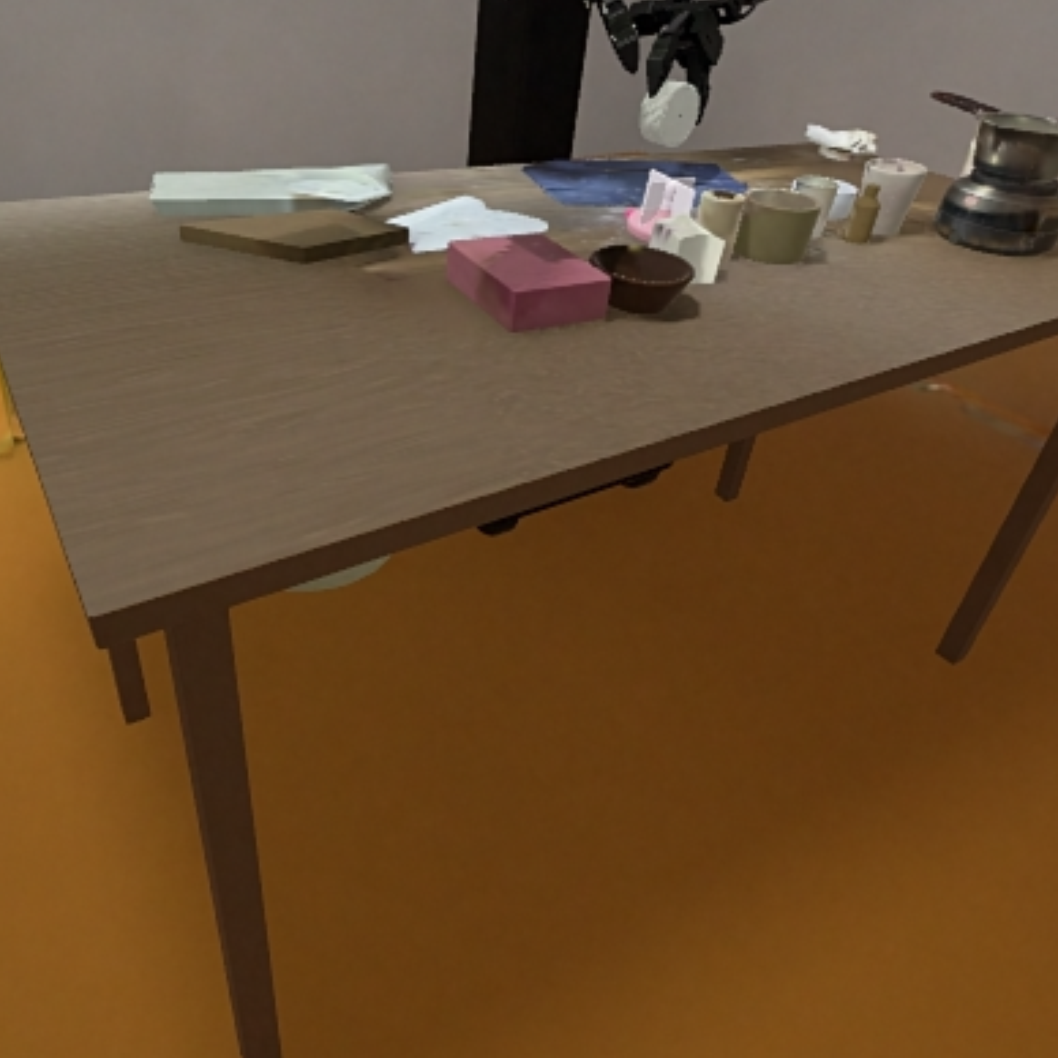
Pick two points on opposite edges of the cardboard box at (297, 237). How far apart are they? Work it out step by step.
Real size ≈ 27.5 cm
Opposite edges: (179, 237), (408, 237)
Size in pixels = 408 - 179 = 229 px
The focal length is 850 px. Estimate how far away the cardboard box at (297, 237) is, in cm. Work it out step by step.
Depth = focal length · real size / size in pixels = 850 · 27.5 / 229 = 102.1 cm
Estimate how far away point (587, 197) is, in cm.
126.7
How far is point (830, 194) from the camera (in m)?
1.13
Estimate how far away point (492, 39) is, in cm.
163.2
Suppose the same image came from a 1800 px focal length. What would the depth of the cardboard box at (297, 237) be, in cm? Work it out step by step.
Depth = focal length · real size / size in pixels = 1800 · 27.5 / 229 = 216.2 cm
